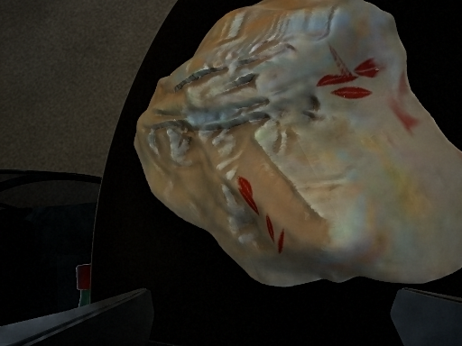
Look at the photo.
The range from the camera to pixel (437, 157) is 26.3 cm.
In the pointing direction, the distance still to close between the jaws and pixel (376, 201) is 11.5 cm.
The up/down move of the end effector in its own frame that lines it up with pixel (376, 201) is 4.3 cm down.
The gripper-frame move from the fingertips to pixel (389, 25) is 12.9 cm to the right, 4.5 cm up and 26.2 cm forward.
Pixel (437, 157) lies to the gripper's right.
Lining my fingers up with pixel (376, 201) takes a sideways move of 8.2 cm to the right.
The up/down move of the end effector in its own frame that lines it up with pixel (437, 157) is 3.6 cm down.
